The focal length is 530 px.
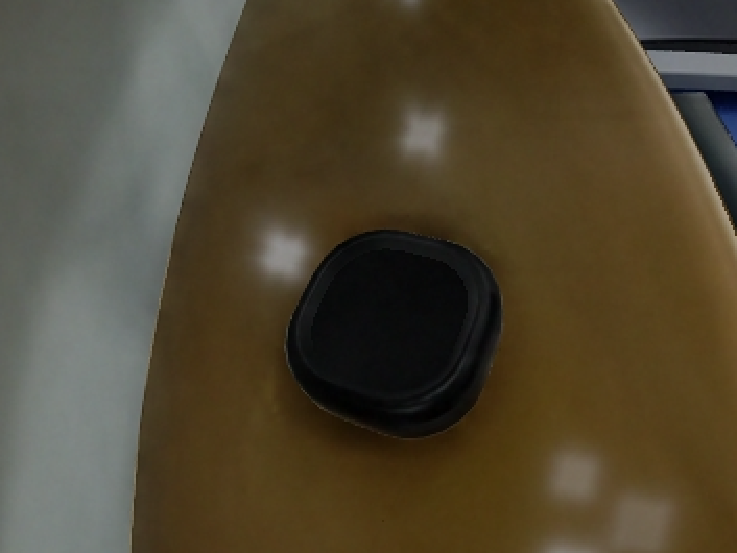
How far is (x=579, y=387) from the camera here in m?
0.135

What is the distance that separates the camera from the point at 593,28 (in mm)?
213

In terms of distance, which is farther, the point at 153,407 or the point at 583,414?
the point at 153,407

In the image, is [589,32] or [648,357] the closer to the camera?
[648,357]

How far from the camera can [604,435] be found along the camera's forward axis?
0.126 meters

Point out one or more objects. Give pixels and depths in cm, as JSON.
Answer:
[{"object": "small black case", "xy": [387, 309], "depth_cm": 13.9}]

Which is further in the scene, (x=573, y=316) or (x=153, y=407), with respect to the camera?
(x=153, y=407)

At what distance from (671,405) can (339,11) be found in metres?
0.250

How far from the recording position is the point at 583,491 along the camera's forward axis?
0.120 metres

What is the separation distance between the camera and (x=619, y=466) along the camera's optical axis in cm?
12.1

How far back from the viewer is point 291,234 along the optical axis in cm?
18.9

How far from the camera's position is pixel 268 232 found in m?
0.193

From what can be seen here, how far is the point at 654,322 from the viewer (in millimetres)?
138

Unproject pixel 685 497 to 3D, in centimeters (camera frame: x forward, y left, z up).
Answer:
(11.1, -8.1, -5.6)

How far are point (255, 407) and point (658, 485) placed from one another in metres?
0.118

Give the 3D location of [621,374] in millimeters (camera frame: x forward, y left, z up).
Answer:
(133, -69, -26)

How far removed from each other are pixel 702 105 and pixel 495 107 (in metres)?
0.244

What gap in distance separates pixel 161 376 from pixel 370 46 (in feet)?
0.571
